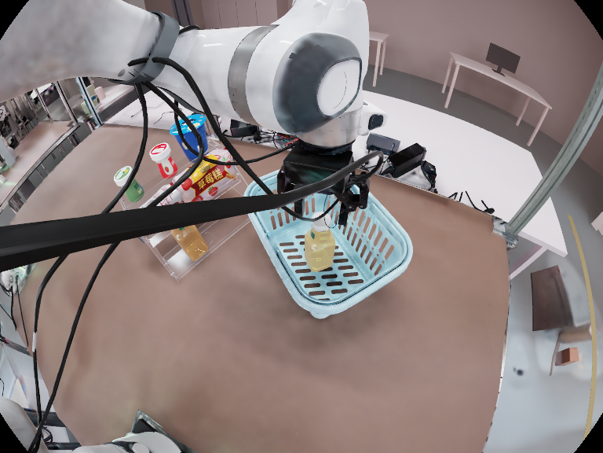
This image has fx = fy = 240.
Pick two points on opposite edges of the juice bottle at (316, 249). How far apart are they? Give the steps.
Actual span ≈ 6.9 cm
Edge pixels: (304, 249), (334, 249)
Span in the image = 334 - 304 = 30 px
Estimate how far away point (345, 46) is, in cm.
15.5
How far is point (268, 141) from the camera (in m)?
0.906
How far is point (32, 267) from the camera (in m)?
0.571
